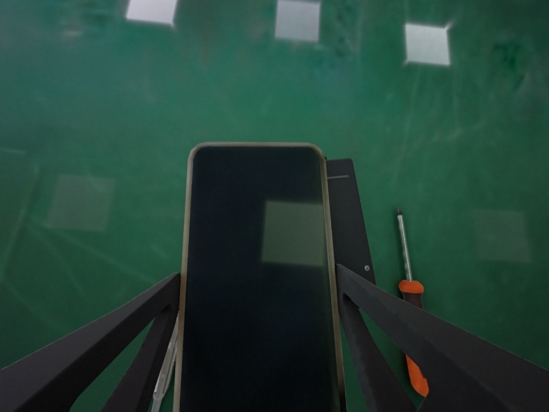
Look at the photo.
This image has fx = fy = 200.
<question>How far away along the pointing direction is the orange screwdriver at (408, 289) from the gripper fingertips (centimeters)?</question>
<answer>4.4 centimeters.</answer>
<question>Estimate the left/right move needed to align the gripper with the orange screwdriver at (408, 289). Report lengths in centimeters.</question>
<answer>Right by 13.6 centimeters.</answer>
